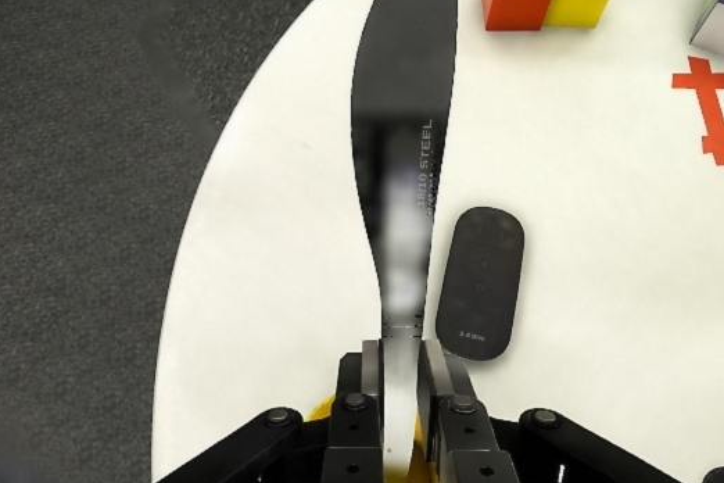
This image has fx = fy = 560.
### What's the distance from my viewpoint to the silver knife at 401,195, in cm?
13.5

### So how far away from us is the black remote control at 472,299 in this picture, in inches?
15.6

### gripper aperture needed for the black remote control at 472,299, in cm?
5.4

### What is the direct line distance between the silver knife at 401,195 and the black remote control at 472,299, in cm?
27.0

